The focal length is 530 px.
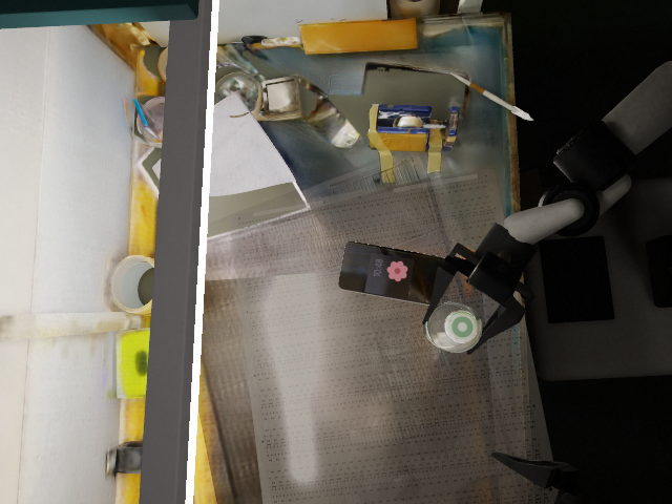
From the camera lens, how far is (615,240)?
126.5 cm

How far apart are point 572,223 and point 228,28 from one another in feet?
2.02

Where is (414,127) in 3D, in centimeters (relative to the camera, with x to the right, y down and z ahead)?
(11.4, -18.1, 77.1)

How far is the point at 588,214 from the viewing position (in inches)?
21.86

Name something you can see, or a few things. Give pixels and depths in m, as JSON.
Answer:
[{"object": "black phone", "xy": [386, 268], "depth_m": 0.808}, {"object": "yellow block", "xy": [328, 43], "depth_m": 0.864}]

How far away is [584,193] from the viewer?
0.56m

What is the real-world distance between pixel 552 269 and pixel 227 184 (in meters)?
0.82

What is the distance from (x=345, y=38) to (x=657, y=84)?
1.527ft

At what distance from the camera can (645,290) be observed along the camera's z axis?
1.24 meters

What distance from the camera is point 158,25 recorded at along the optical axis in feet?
2.79

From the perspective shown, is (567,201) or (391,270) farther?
(391,270)

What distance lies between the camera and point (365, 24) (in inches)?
32.91

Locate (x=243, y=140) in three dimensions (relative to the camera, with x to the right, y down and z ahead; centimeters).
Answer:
(-15.2, -18.3, 86.5)

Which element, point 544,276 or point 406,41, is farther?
point 544,276

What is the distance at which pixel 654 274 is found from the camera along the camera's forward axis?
1.22 meters

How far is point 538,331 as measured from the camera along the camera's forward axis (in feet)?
4.17

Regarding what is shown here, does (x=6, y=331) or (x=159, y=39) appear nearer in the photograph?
(x=6, y=331)

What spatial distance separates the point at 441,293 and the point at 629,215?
0.89m
